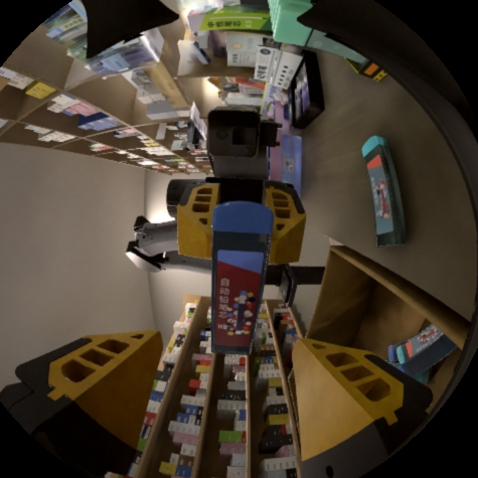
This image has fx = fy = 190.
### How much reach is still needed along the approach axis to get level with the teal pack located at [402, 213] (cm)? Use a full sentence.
Along the tool axis, the teal pack located at [402, 213] sits beyond the tool tip by 6.3cm.

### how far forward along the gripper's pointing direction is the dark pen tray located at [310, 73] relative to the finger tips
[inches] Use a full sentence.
Counting only the direction the gripper points, the dark pen tray located at [310, 73] is ahead of the jaw tips by 10.4in.

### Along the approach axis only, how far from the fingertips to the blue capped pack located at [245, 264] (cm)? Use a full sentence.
Depth-wise, along the approach, the blue capped pack located at [245, 264] lies in front of the fingers by 2.8cm.

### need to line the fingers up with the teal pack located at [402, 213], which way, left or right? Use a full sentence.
Compared with the jaws, the teal pack located at [402, 213] is off to the right.

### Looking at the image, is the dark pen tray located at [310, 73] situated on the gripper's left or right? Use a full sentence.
To center on the dark pen tray located at [310, 73], the arm must translate right.

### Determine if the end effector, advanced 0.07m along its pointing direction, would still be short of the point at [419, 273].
no

